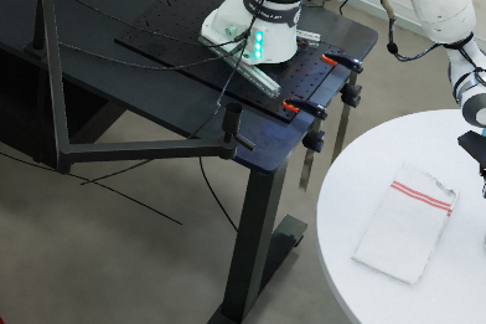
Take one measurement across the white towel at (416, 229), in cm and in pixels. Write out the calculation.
Physical span: about 15.0 cm
Edges: (377, 208), (438, 242)
Span in pixels = sqrt((438 - 377)^2 + (242 - 208)^2) = 70 px
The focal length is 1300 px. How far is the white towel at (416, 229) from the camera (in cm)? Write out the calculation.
Distance from the camera = focal length * physical span / span in pixels = 1300 * 15.0 / 70 = 278.6 cm
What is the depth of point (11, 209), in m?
3.71
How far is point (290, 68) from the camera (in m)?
2.99
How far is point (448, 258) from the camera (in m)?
2.79
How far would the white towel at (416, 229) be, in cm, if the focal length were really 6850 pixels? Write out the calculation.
Distance from the camera = focal length * physical span / span in pixels = 6850 * 15.0 / 70 = 1467.9 cm
